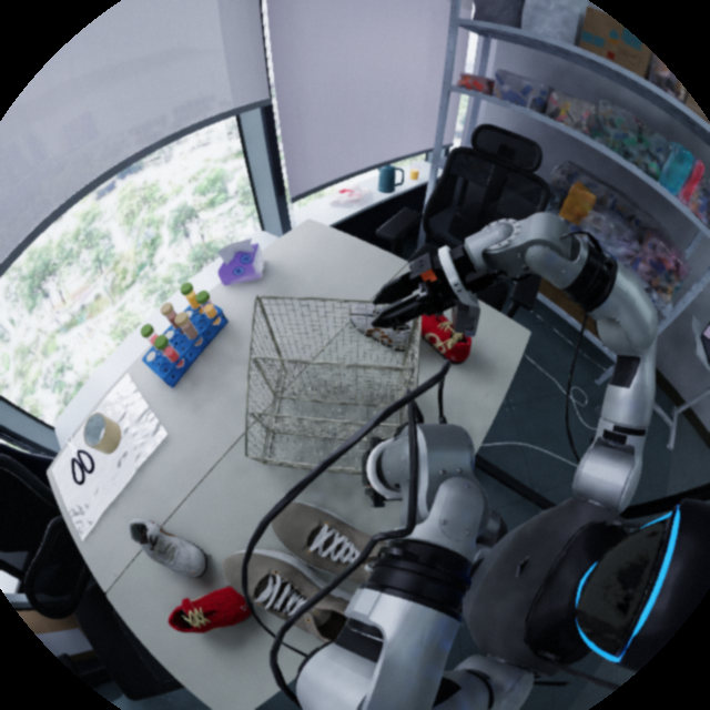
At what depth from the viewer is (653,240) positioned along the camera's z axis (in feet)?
2.508

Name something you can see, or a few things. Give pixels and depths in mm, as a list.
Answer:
- plastic bag (139, 445): 522 mm
- wire basket (262, 458): 416 mm
- blue tube rack (178, 371): 620 mm
- beige tape roll (114, 432): 506 mm
- small red shoe (200, 614): 316 mm
- small grey shoe (172, 548): 381 mm

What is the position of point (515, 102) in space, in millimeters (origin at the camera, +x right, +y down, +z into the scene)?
(734, -1156, 840)

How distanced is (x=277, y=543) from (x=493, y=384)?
1.817 feet

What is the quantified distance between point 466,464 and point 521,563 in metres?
0.177

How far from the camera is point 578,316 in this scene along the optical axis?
1.337m

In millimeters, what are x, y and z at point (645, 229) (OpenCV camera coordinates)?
(1493, -648, 870)

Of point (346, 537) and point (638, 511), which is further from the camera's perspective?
point (638, 511)

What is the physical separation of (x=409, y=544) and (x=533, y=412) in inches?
61.04

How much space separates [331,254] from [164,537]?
0.825m

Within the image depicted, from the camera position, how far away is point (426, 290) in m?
0.295

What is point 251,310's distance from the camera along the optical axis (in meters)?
0.720

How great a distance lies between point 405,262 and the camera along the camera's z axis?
812 millimetres

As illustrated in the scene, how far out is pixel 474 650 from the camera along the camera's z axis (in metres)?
0.750

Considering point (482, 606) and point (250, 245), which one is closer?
point (482, 606)

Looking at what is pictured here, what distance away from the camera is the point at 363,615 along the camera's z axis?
0.108 metres

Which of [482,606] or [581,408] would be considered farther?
[581,408]

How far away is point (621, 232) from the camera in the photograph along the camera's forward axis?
0.880 meters
